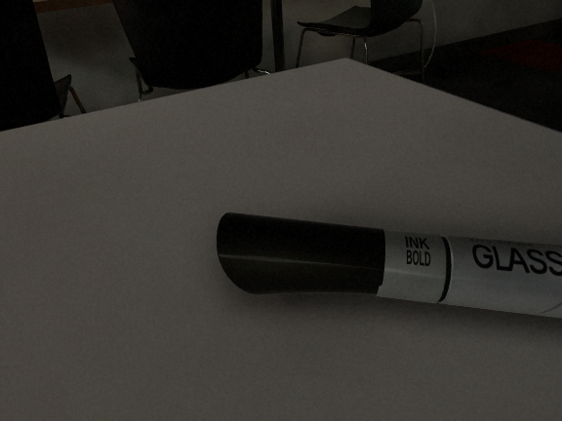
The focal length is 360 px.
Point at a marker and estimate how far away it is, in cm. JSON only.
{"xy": [502, 280], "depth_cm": 7.5}
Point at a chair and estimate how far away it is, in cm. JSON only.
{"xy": [370, 24], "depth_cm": 147.5}
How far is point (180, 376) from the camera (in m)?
0.081
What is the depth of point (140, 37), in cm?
107.1
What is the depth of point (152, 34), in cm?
106.9
